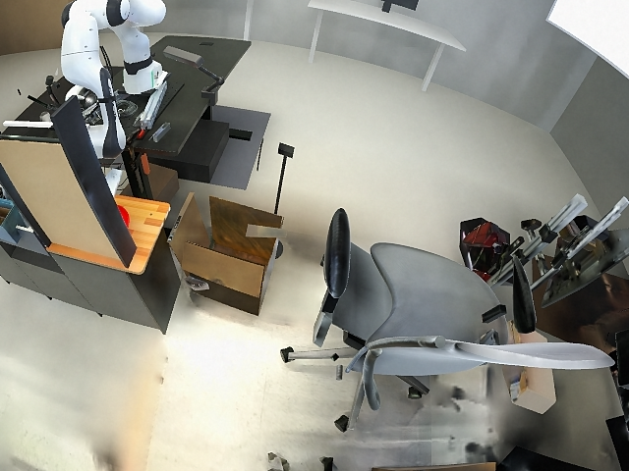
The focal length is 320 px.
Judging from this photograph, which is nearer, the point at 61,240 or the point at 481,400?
the point at 61,240

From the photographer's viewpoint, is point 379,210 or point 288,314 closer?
point 288,314

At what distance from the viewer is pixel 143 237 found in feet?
3.070

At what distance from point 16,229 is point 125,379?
772 mm

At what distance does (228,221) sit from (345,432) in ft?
3.575

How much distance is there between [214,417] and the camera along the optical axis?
114.1cm

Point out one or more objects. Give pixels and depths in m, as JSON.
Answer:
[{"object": "open carton", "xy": [227, 272], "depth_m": 1.242}]

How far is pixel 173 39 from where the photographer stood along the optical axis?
1646 mm

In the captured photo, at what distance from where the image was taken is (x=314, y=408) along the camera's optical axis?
1.249 m

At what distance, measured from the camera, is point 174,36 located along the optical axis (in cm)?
168.2

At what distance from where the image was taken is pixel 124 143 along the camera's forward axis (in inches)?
30.50

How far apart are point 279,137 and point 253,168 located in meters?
0.399

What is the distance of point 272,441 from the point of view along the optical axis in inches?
44.52

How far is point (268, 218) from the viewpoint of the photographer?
54.97 inches

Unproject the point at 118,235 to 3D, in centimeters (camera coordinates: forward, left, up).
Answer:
(77.2, 53.6, -0.1)

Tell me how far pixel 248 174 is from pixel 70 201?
1382 mm

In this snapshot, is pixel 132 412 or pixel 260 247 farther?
pixel 260 247

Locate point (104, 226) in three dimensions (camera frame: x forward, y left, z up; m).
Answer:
(0.689, 0.523, 0.023)
